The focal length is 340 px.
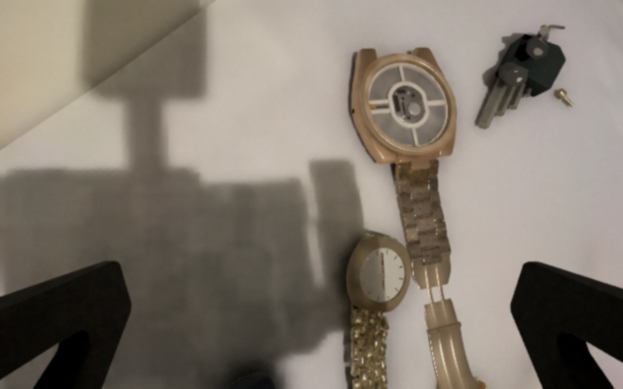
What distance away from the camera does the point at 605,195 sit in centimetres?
20.5

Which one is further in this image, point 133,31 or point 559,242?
point 559,242

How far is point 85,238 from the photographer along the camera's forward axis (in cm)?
13.6

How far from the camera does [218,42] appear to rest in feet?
0.532

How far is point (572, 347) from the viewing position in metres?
0.065

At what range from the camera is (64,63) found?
5.84 inches

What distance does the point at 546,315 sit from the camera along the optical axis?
6.8 cm

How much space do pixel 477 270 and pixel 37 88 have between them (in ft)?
0.724

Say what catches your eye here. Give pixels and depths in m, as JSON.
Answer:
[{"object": "large gold watch", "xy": [405, 94], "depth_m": 0.171}, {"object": "small gold watch", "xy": [385, 282], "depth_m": 0.153}]

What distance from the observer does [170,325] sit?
0.138 meters

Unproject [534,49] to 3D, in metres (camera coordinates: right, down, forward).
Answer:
(0.117, -0.076, 0.179)

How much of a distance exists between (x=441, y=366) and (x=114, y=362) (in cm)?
14.2

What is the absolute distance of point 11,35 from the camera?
5.71 inches

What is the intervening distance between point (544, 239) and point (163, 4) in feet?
0.764

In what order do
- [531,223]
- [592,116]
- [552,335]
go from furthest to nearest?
1. [592,116]
2. [531,223]
3. [552,335]

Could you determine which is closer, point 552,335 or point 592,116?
point 552,335

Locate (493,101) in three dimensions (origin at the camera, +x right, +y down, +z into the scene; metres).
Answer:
(0.100, -0.051, 0.187)
